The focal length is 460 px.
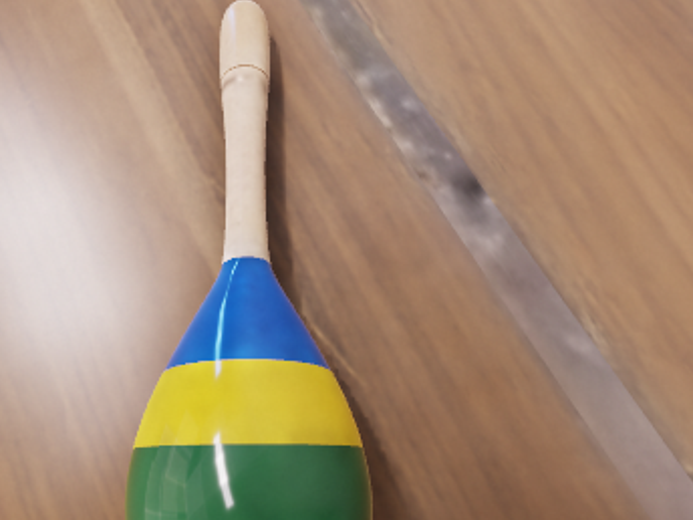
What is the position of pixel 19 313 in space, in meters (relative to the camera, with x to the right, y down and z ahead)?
(-0.106, 0.017, 0.125)

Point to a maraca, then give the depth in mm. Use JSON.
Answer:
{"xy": [264, 444], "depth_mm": 85}

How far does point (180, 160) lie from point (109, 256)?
4.2 cm

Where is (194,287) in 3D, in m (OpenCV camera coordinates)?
(-0.053, 0.009, 0.142)

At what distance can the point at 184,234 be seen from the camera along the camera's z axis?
146 millimetres

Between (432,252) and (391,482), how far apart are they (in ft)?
0.241

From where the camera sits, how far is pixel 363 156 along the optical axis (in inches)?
6.72

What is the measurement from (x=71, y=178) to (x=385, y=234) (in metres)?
0.110

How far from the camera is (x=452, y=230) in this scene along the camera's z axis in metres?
0.170

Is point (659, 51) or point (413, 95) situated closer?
point (413, 95)

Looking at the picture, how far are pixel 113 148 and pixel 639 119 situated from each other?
0.191 meters

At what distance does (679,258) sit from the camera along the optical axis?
187 mm

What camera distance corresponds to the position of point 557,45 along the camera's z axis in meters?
0.204

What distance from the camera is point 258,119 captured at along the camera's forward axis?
0.143 m

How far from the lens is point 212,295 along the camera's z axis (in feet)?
0.373

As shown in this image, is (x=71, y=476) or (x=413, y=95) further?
(x=413, y=95)

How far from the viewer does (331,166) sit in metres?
0.166

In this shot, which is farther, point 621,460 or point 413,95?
point 413,95
